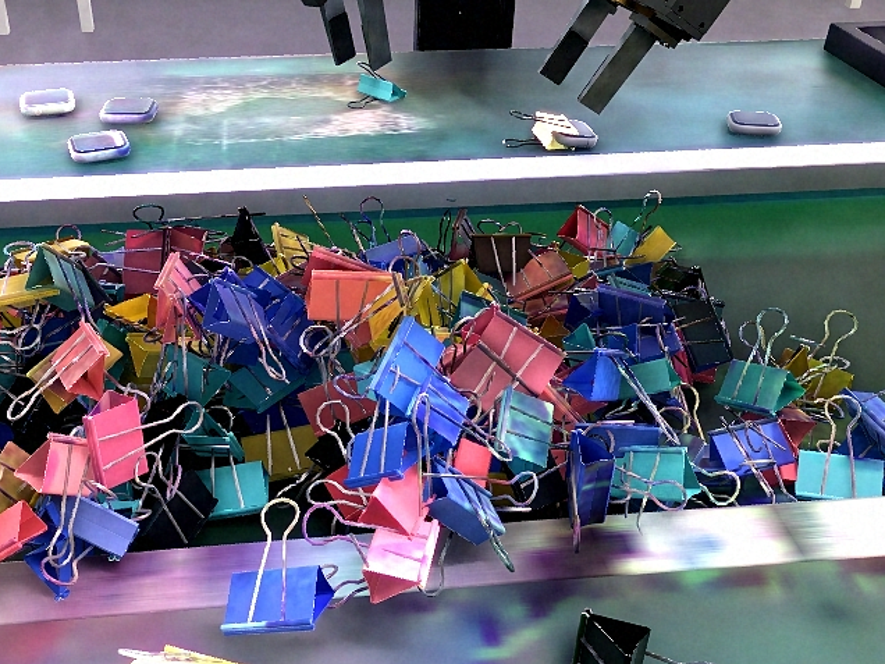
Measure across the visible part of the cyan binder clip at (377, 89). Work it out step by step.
Real size ≈ 4.8 cm
Edges: (359, 85), (406, 96)
Apparent size = √((406 − 359)² + (96 − 85)²) = 48 px
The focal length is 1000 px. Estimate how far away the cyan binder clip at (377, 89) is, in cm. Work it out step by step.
Depth = focal length × real size ÷ apparent size = 1000 × 4.8 ÷ 48 = 100.0 cm
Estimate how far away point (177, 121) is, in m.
0.943
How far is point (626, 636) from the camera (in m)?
0.402
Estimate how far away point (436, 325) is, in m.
0.501
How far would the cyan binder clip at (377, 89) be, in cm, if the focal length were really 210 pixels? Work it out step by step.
Depth = focal length × real size ÷ apparent size = 210 × 4.8 ÷ 48 = 21.0 cm
